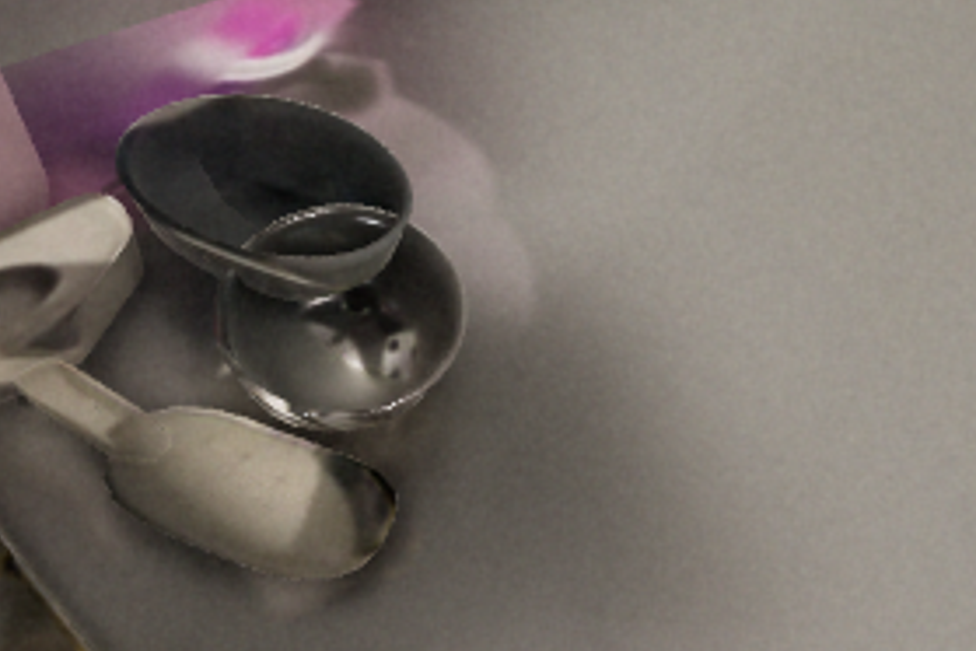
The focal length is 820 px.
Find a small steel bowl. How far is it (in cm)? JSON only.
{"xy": [295, 365], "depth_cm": 33.0}
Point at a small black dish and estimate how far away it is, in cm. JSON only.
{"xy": [239, 176], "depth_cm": 37.3}
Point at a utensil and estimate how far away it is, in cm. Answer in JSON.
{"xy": [176, 484], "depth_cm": 28.3}
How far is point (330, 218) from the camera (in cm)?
33.7
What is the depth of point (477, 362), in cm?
35.5
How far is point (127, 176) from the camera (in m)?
0.31
